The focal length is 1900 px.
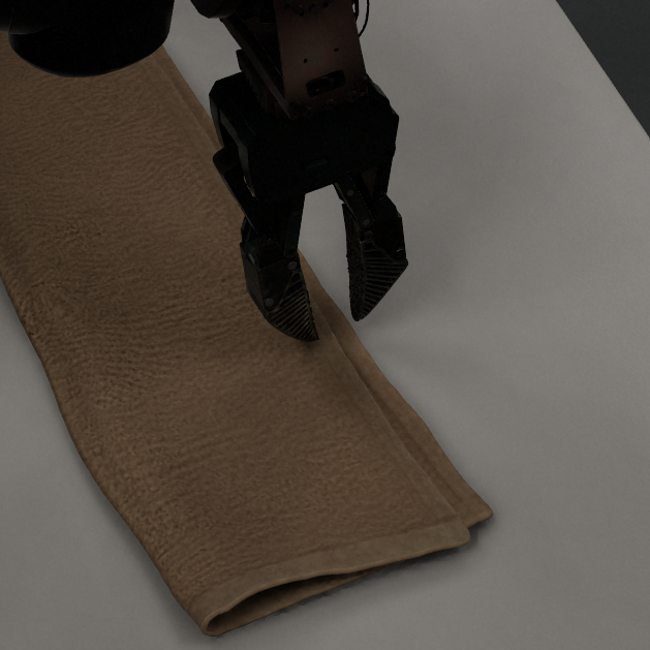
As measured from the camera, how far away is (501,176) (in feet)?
3.898

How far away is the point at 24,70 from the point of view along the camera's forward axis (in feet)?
4.239

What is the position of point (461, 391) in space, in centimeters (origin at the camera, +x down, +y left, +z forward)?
(3.7, -7.6, 105.3)

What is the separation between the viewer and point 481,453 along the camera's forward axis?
1.018 metres

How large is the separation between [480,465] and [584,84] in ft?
1.138

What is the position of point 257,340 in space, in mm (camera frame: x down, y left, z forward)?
(9, 38, 1081)

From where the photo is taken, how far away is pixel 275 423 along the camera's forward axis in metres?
1.033

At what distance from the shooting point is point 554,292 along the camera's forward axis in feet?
3.631

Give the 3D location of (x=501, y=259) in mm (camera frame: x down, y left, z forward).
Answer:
(-39, -105, 1131)

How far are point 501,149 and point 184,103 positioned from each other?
21.2cm

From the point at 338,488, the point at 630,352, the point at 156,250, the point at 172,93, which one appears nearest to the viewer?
the point at 338,488

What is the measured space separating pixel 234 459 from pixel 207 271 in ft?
0.509

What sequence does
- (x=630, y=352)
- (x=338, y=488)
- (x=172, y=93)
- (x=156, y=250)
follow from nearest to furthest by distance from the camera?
(x=338, y=488), (x=630, y=352), (x=156, y=250), (x=172, y=93)

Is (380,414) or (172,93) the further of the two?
(172,93)

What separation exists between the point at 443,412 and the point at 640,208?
0.209m

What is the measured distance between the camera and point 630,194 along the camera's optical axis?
45.93 inches

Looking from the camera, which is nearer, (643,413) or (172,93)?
(643,413)

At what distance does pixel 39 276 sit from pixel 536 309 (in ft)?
0.967

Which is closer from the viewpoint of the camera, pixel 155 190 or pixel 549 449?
pixel 549 449

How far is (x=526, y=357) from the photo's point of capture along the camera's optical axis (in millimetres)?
1070

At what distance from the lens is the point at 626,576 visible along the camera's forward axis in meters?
0.951

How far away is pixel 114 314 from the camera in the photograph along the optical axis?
1105mm

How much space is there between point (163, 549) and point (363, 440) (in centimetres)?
12.6
